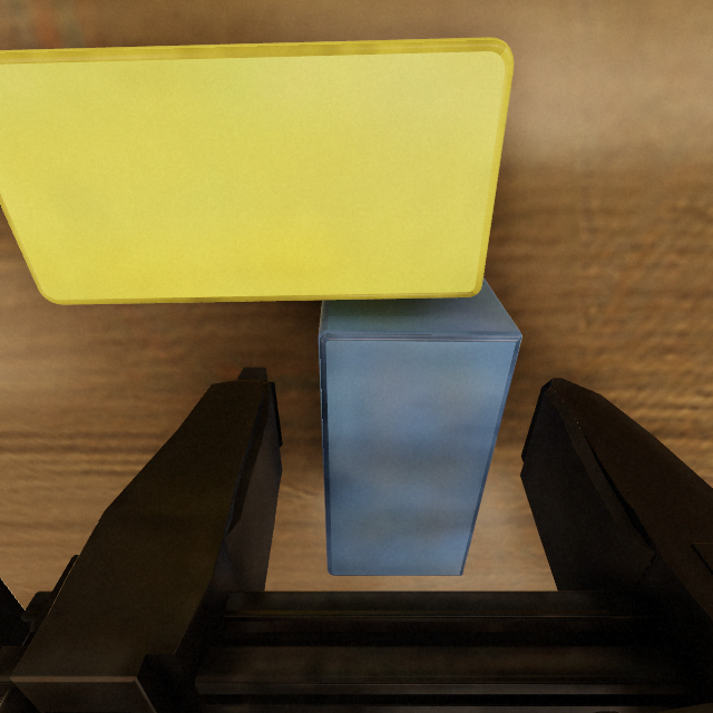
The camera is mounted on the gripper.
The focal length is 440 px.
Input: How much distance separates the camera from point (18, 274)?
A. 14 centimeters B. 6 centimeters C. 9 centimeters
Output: C.
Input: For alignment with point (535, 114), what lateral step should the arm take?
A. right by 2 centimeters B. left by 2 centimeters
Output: A.
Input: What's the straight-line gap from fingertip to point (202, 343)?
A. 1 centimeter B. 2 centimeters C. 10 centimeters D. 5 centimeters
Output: D.
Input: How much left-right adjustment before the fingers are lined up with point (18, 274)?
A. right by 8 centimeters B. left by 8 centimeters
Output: B.
